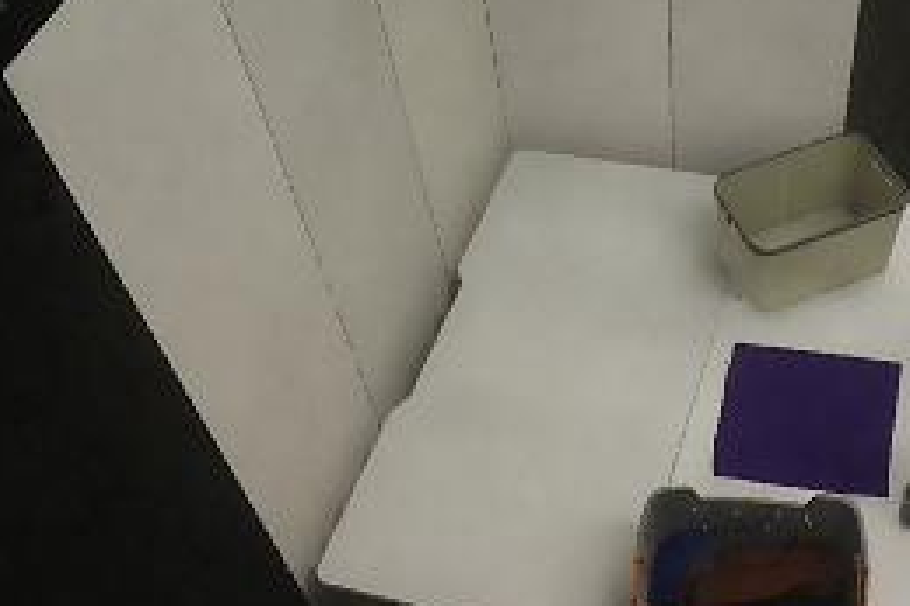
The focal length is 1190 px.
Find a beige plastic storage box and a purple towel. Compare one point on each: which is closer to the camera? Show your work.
Beige plastic storage box: pixel (820, 194), depth: about 261.5 cm
Purple towel: pixel (806, 432), depth: about 231.8 cm
Compare the depths: 231.8 < 261.5
Closer to the camera: purple towel
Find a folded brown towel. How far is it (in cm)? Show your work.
Location: (778, 583)
Edge pixels: (686, 593), (843, 569)
Size in pixels = sqrt((843 - 686)^2 + (593 - 569)^2) = 159 px
Actual size: about 27.6 cm
Depth = focal length * actual size / size in pixels = 1190 * 27.6 / 159 = 206.6 cm
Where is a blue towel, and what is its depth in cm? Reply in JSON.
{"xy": [677, 544], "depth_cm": 210.9}
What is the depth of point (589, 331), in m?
2.521
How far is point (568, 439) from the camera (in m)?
2.363
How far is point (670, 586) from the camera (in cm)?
208.8
